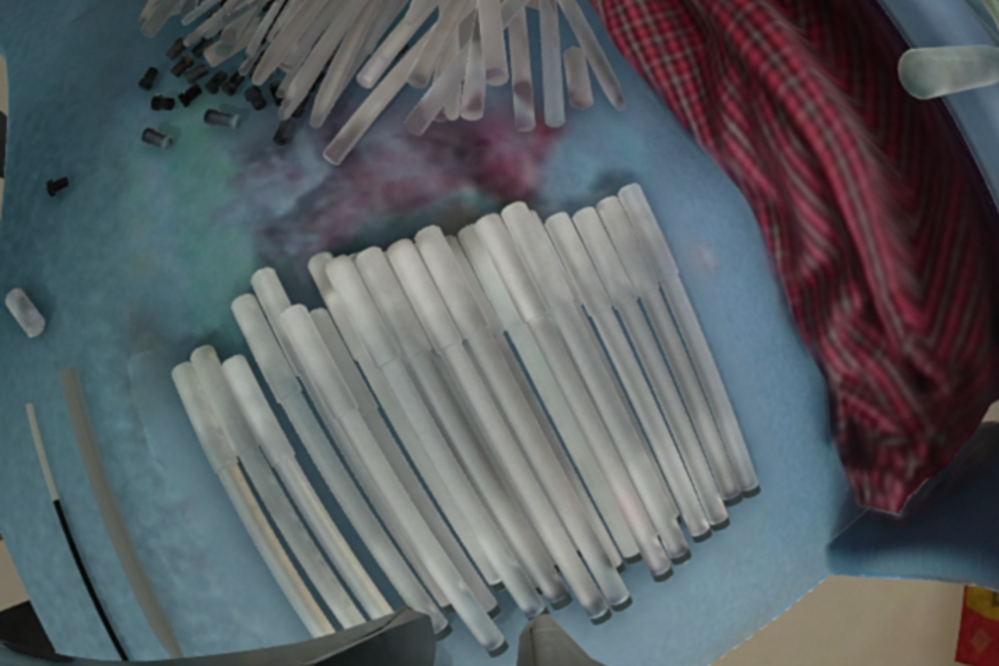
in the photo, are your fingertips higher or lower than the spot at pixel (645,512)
lower
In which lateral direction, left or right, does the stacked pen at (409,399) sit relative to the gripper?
left
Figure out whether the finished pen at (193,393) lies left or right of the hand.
left
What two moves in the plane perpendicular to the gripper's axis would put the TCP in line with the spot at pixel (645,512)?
right: 53 millimetres, then down: 51 millimetres
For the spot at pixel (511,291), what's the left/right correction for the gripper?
right: 3 millimetres
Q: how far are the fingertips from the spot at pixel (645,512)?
about 117 millimetres
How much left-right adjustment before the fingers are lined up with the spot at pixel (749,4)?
right: 90 millimetres
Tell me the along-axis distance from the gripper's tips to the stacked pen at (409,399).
about 90 millimetres
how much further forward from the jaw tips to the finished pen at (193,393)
about 81 millimetres
